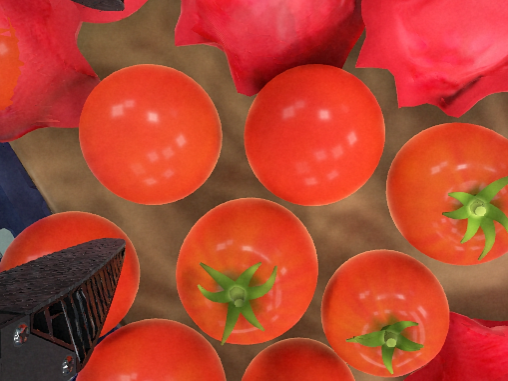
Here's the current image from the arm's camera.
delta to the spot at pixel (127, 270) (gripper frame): 2 cm to the left, then 6 cm down, then 3 cm forward
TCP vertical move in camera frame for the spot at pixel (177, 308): down
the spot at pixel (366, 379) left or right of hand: right
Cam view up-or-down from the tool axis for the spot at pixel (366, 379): down
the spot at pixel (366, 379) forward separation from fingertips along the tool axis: 8 cm
